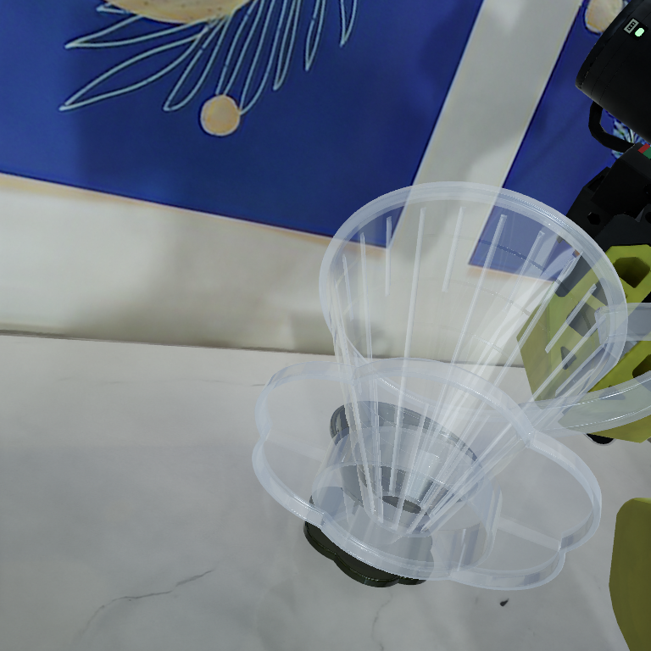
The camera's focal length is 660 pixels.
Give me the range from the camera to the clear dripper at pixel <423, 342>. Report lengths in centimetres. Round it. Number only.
18
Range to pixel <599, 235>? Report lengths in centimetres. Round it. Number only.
23
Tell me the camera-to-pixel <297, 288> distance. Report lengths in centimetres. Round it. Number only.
70
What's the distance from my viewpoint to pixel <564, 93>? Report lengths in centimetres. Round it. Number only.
75
